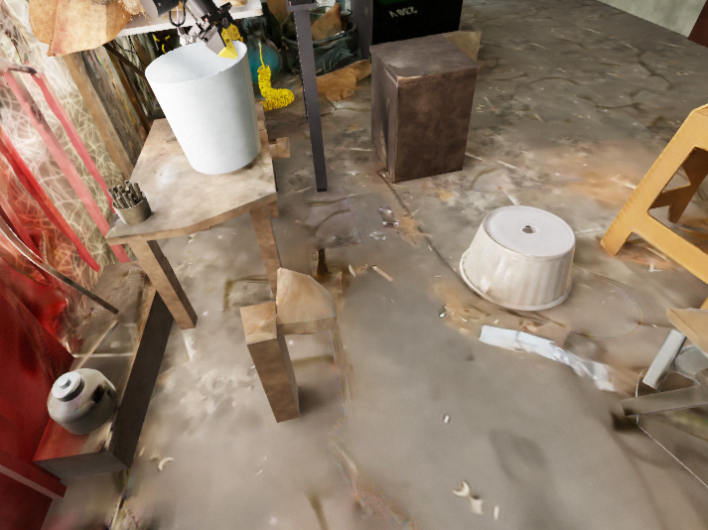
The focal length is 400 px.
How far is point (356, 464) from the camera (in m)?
0.81
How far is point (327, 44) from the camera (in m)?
2.44
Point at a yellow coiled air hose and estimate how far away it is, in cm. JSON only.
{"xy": [262, 75], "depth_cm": 203.0}
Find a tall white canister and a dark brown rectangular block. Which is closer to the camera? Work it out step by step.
Tall white canister: pixel (214, 141), depth ~ 88.5 cm
Dark brown rectangular block: pixel (403, 122), depth ~ 139.6 cm
Depths: 88.5 < 139.6
Closer: tall white canister
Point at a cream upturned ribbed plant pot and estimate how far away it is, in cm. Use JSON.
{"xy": [531, 267], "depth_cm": 98.8}
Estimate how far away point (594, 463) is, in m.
0.77
